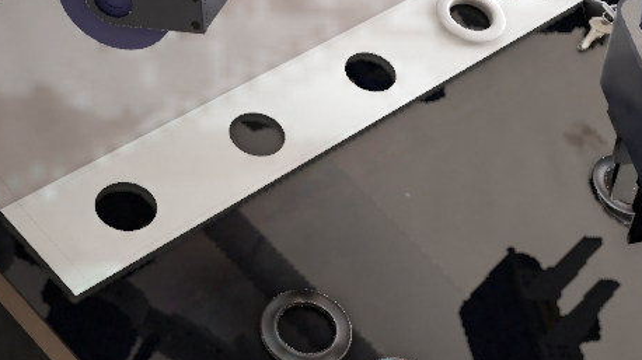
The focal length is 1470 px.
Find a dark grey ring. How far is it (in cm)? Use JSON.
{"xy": [272, 345], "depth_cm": 103.9}
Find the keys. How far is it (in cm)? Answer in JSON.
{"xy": [595, 16], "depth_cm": 138.4}
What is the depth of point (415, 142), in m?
1.215
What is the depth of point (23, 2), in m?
1.172
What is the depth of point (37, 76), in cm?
112.6
